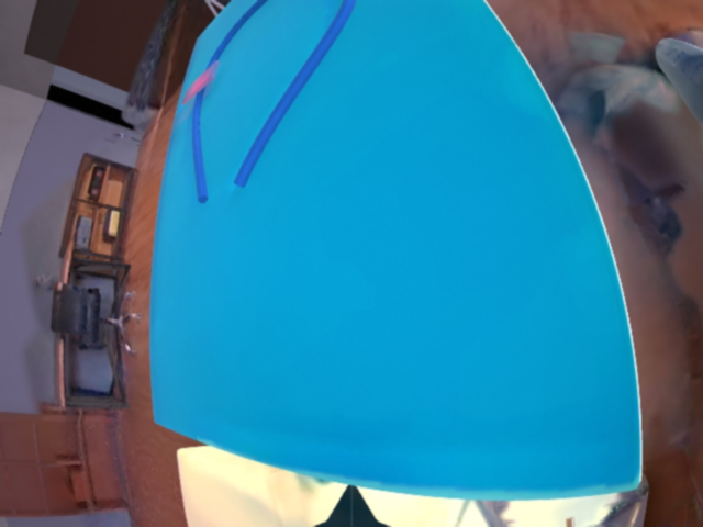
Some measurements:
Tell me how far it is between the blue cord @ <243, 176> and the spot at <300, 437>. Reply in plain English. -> Between the blue cord @ <243, 176> and the spot at <300, 437>, the distance is 96 millimeters.
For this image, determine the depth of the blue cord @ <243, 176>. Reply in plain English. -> The camera depth at the blue cord @ <243, 176> is 126 millimeters.
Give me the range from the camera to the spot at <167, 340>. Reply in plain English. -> Seen from the camera, the spot at <167, 340> lies at a depth of 154 millimeters.
